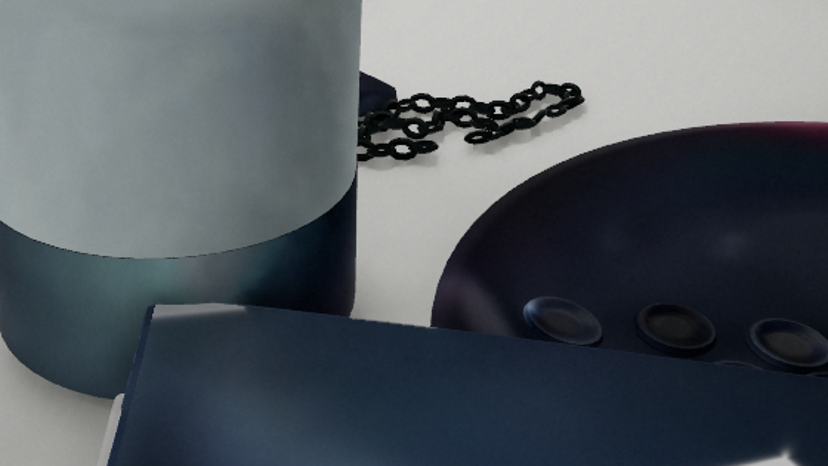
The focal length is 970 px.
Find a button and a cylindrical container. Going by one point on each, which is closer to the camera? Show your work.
Button: pixel (697, 336), depth ≈ 23.1 cm
Cylindrical container: pixel (90, 73), depth ≈ 17.4 cm
Compare the depths: 17.4 < 23.1
Answer: cylindrical container
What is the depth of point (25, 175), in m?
0.189
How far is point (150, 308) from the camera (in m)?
0.195
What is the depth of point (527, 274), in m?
0.247
